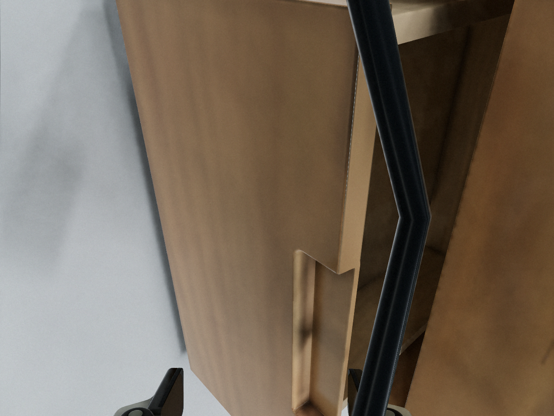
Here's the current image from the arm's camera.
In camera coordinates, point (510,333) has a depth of 223 millimetres.
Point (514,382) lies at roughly 233 millimetres from the camera.
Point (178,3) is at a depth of 169 millimetres.
